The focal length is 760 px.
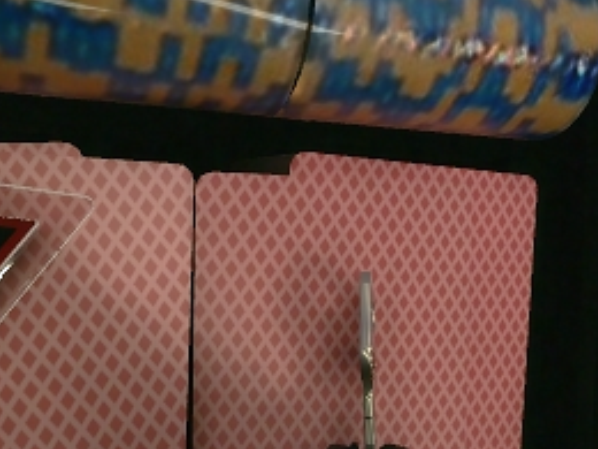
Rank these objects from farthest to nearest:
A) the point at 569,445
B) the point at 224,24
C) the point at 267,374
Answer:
1. the point at 569,445
2. the point at 267,374
3. the point at 224,24

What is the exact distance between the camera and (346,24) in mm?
135

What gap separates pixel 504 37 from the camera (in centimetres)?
14.7

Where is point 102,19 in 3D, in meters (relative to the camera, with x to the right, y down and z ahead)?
(-0.030, -0.031, 0.122)

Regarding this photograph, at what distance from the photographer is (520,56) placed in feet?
0.492

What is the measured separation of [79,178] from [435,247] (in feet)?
0.246

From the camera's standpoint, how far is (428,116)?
155mm

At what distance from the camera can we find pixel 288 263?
0.507 feet

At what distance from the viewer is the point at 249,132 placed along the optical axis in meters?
0.153

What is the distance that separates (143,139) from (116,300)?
1.34 inches

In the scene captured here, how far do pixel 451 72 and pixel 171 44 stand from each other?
0.176 ft

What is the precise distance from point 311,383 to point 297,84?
0.061 m

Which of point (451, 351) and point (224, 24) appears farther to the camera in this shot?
point (451, 351)

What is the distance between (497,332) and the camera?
0.175m

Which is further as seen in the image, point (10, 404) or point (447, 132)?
point (447, 132)

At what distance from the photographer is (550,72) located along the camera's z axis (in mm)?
154

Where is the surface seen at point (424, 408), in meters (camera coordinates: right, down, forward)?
(0.028, 0.041, 0.167)
